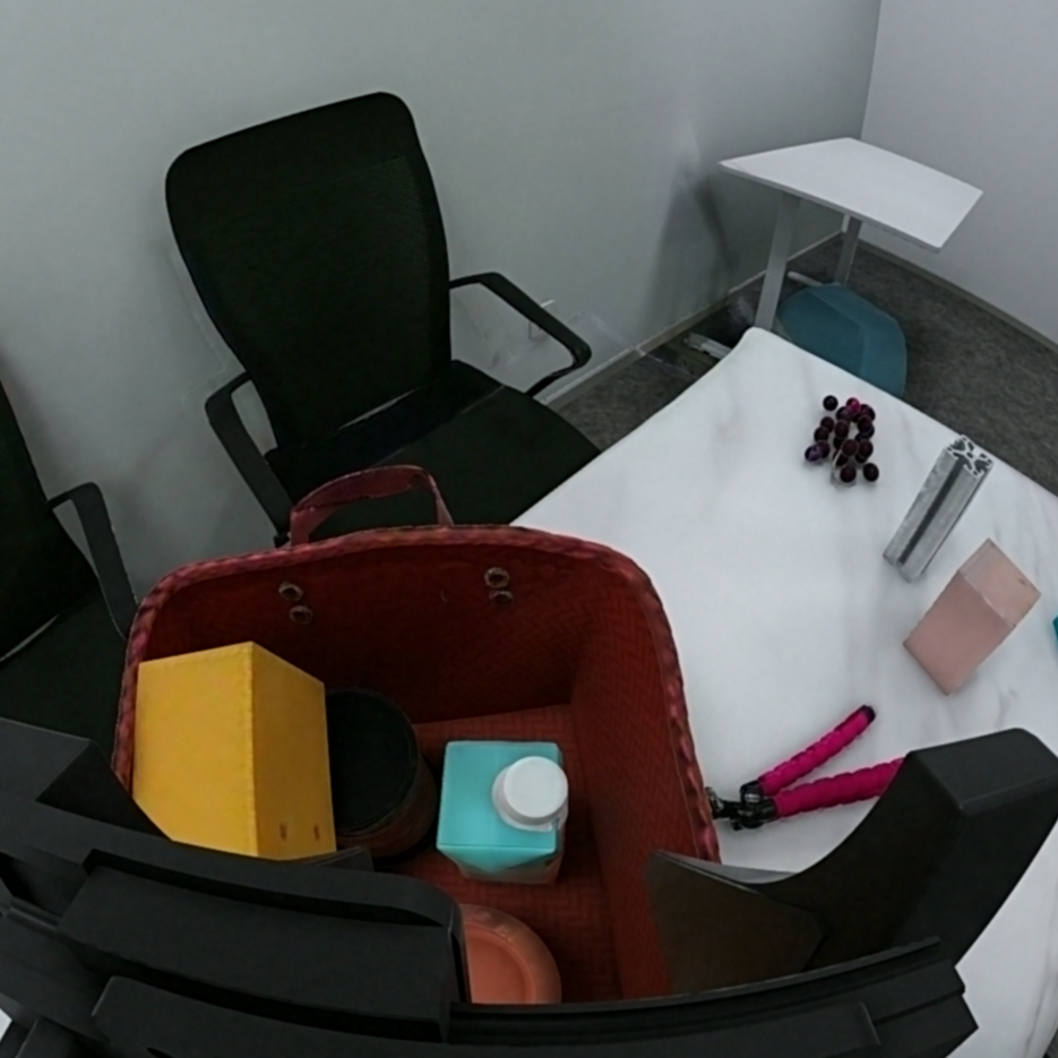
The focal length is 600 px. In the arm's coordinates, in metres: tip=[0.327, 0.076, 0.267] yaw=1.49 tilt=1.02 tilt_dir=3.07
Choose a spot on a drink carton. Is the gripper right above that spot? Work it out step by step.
Drink carton: at (502, 843)
Where the gripper would land: (522, 915)
Gap right in the image ≈ -0.006 m
Gap up in the image ≈ 0.024 m
Image right, in the arm's axes = (cos(yaw), sin(yaw)) = (cos(1.49), sin(1.49)) = (0.081, 0.997)
Image up, in the arm's axes = (-sin(yaw), cos(yaw)) = (-0.997, 0.081)
Move = gap right × image right + gap up × image up = -0.006 × (0.081, 0.997) + 0.024 × (-0.997, 0.081) = (-0.024, -0.004) m
Goal = tip + move = (0.327, 0.076) + (-0.024, -0.004) = (0.303, 0.072) m
Distance to move = √((-0.024)² + (-0.004)²) = 0.024 m
Lined up (within 0.02 m)? 0.024 ≥ 0.02, so no
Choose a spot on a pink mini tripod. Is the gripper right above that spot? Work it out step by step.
Pink mini tripod: at (748, 809)
Where the gripper would land: (522, 915)
Gap right in the image ≈ 0.141 m
Gap up in the image ≈ 0.055 m
Image right, in the arm's axes = (cos(yaw), sin(yaw)) = (cos(1.49), sin(1.49)) = (0.081, 0.997)
Image up, in the arm's axes = (-sin(yaw), cos(yaw)) = (-0.997, 0.081)
Move = gap right × image right + gap up × image up = 0.141 × (0.081, 0.997) + 0.055 × (-0.997, 0.081) = (-0.043, 0.145) m
Goal = tip + move = (0.327, 0.076) + (-0.043, 0.145) = (0.284, 0.221) m
Distance to move = √((-0.043)² + 0.145²) = 0.151 m
Lined up (within 0.02 m)? 0.151 ≥ 0.02, so no
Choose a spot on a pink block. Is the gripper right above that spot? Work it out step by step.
Pink block: at (944, 648)
Where the gripper would land: (522, 915)
Gap right in the image ≈ 0.331 m
Gap up in the image ≈ 0.150 m
Image right, in the arm's axes = (cos(yaw), sin(yaw)) = (cos(1.49), sin(1.49)) = (0.081, 0.997)
Image up, in the arm's axes = (-sin(yaw), cos(yaw)) = (-0.997, 0.081)
Move = gap right × image right + gap up × image up = 0.331 × (0.081, 0.997) + 0.150 × (-0.997, 0.081) = (-0.123, 0.342) m
Goal = tip + move = (0.327, 0.076) + (-0.123, 0.342) = (0.204, 0.418) m
Distance to move = √((-0.123)² + 0.342²) = 0.363 m
Lined up (within 0.02 m)? 0.363 ≥ 0.02, so no
